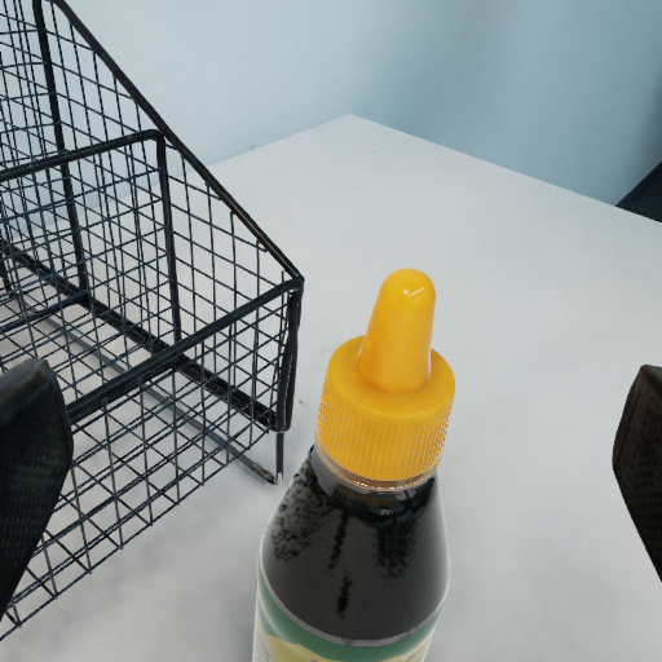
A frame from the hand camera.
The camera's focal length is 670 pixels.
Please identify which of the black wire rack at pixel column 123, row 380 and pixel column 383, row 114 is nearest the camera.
black wire rack at pixel column 123, row 380
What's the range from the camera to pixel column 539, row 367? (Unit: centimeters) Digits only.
41.3
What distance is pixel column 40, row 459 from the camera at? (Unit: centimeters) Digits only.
11.2
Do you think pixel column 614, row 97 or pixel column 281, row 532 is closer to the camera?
pixel column 281, row 532
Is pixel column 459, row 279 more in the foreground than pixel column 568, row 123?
yes
